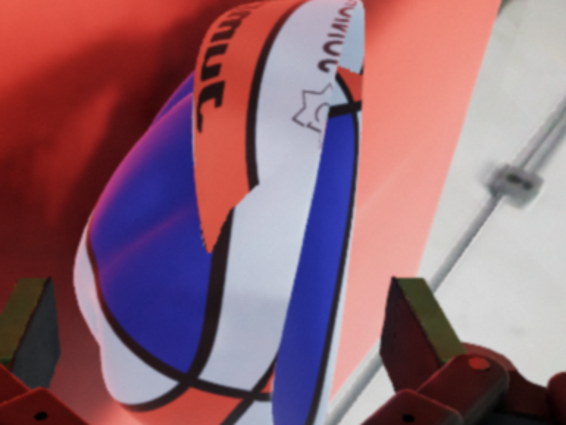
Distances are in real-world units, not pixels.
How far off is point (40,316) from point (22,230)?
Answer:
Around 2.4 in.
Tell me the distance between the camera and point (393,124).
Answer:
Around 19.1 in.
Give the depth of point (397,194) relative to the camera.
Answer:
Around 22.9 in.
